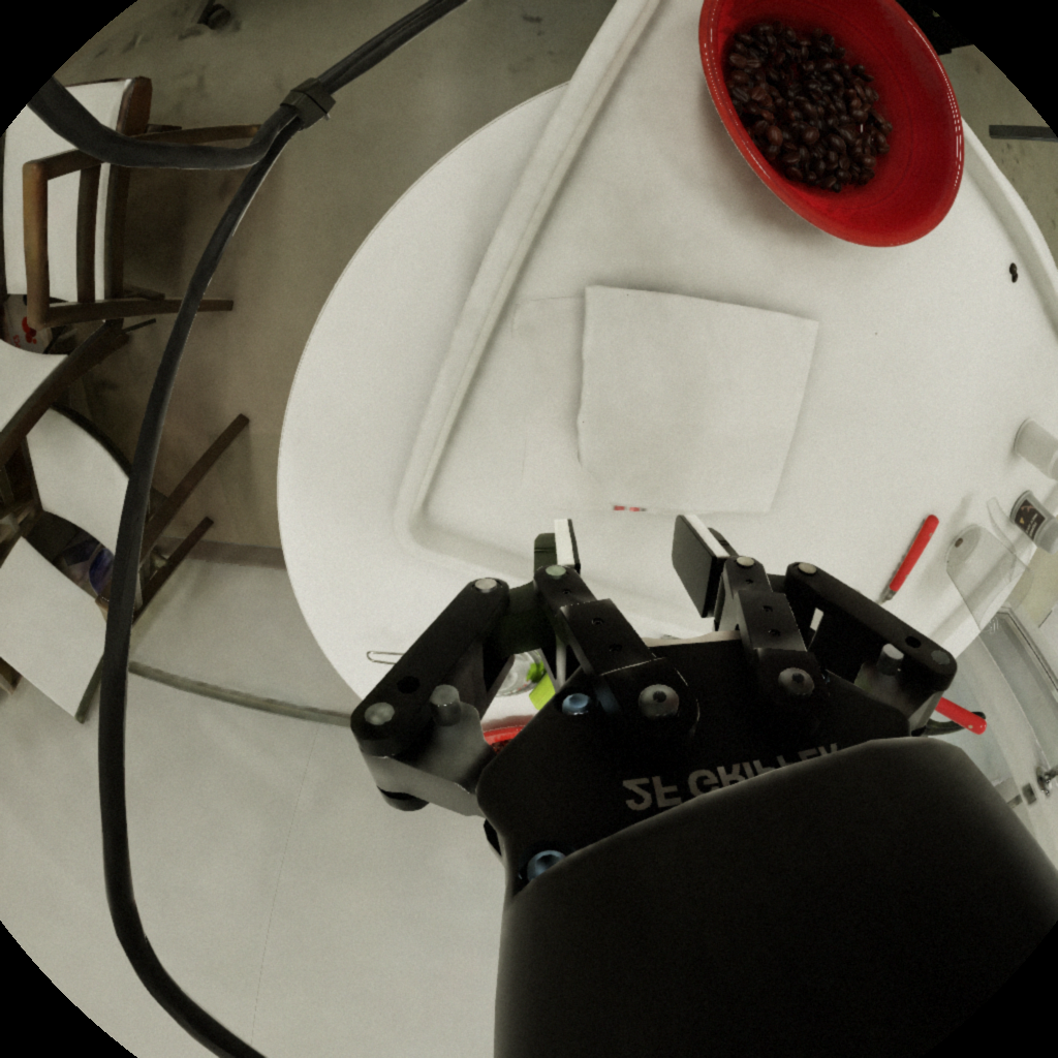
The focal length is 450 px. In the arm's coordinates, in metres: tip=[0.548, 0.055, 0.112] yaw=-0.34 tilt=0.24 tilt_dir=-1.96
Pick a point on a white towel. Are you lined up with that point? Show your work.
White towel: pixel (722, 411)
Spot straight below the gripper: (591, 419)
Gap right in the image ≈ 0.079 m
Gap up in the image ≈ 0.008 m
Image right, in the arm's axes = (cos(yaw), sin(yaw)) = (cos(-0.34), sin(-0.34)) = (0.943, -0.333)
Image up, in the arm's axes = (-sin(yaw), cos(yaw)) = (0.333, 0.943)
Move = gap right * image right + gap up * image up = 0.079 * (0.943, -0.333) + 0.008 * (0.333, 0.943) = (0.077, -0.019) m
New position = tip + move = (0.548, 0.055) + (0.077, -0.019) = (0.625, 0.036) m
Distance to move = sqrt(0.077^2 + (-0.019)^2) = 0.079 m
Lined up (within 0.02 m)? 0.079 >= 0.02, so no
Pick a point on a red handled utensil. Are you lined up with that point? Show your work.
Red handled utensil: pixel (915, 553)
Spot straight below the gripper: (591, 419)
Gap right in the image ≈ 0.319 m
Gap up in the image ≈ -0.116 m
Image right, in the arm's axes = (cos(yaw), sin(yaw)) = (cos(-0.34), sin(-0.34)) = (0.943, -0.333)
Image up, in the arm's axes = (-sin(yaw), cos(yaw)) = (0.333, 0.943)
Move = gap right * image right + gap up * image up = 0.319 * (0.943, -0.333) + (-0.116) * (0.333, 0.943) = (0.262, -0.216) m
New position = tip + move = (0.548, 0.055) + (0.262, -0.216) = (0.810, -0.161) m
Distance to move = sqrt(0.262^2 + (-0.216)^2) = 0.340 m
Lined up (within 0.02 m)? 0.340 >= 0.02, so no
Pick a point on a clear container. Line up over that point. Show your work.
Clear container: pixel (992, 561)
Spot straight below the gripper: (591, 419)
Gap right in the image ≈ 0.391 m
Gap up in the image ≈ -0.094 m
Image right, in the arm's axes = (cos(yaw), sin(yaw)) = (cos(-0.34), sin(-0.34)) = (0.943, -0.333)
Image up, in the arm's axes = (-sin(yaw), cos(yaw)) = (0.333, 0.943)
Move = gap right * image right + gap up * image up = 0.391 * (0.943, -0.333) + (-0.094) * (0.333, 0.943) = (0.337, -0.219) m
New position = tip + move = (0.548, 0.055) + (0.337, -0.219) = (0.885, -0.164) m
Distance to move = sqrt(0.337^2 + (-0.219)^2) = 0.402 m
Lined up before the move (within 0.02 m)? 0.402 >= 0.02, so no
